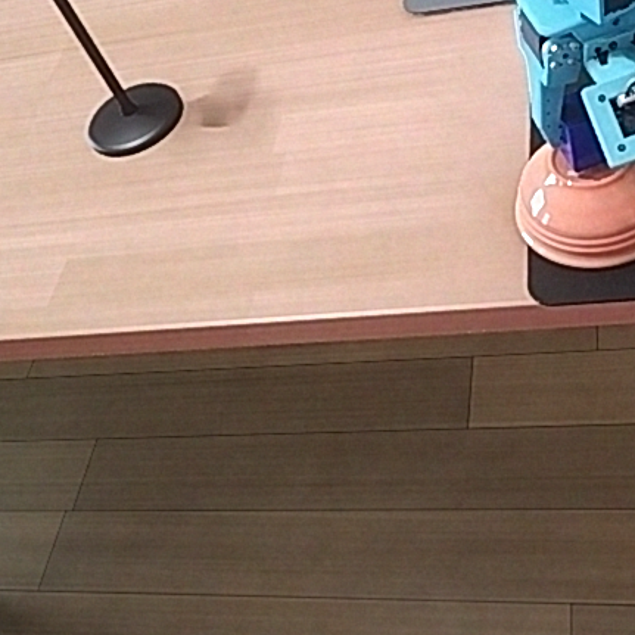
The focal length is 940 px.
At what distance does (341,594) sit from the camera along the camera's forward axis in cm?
129.8

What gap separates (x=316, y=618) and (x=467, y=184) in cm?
83.1

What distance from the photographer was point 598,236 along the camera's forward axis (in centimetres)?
53.5

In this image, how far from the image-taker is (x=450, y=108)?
678 mm

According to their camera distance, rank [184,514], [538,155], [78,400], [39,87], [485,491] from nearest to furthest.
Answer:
[538,155]
[39,87]
[485,491]
[184,514]
[78,400]

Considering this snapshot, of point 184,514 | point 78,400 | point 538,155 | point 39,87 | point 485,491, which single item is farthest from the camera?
point 78,400

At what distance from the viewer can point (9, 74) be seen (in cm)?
90.3

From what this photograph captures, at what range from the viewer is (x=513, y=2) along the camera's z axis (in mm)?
728

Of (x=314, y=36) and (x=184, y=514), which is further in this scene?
(x=184, y=514)

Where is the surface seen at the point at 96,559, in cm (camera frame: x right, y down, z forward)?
(-32.6, 35.7, 146.2)

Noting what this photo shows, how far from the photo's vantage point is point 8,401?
1716 mm

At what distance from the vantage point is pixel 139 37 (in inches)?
34.31

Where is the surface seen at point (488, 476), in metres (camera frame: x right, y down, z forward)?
(0.240, 0.222, 1.324)

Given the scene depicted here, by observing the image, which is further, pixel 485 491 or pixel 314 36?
pixel 485 491

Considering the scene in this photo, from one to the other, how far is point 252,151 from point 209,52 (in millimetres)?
151

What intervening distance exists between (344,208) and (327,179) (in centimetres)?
3.5

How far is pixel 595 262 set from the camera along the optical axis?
0.548 metres

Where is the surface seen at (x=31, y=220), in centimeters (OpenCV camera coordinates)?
(-22.4, -7.8, 75.6)

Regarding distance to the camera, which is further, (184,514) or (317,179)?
(184,514)

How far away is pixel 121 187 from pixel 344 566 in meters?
0.750

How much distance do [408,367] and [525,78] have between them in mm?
843

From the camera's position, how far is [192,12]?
2.852ft

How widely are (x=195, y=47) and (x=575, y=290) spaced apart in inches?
17.62
